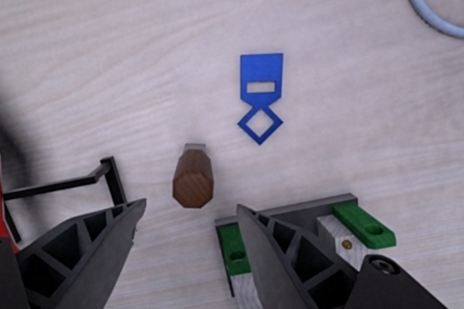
(1) Are the gripper fingertips closer than 7.6 cm to the rack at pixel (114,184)?
Solution: nope
(2) Are the gripper fingertips closer than 10 cm to the wire display stand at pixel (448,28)?
Solution: nope
(3) Are the gripper fingertips closer than 20 cm to the blue slotted plate at pixel (256,70)?
Solution: yep
(4) Are the gripper fingertips closer than 39 cm to the spot at pixel (31,65)?
Solution: yep
(5) Are the gripper fingertips closer than 10 cm to the spot at pixel (401,178)?
Solution: nope
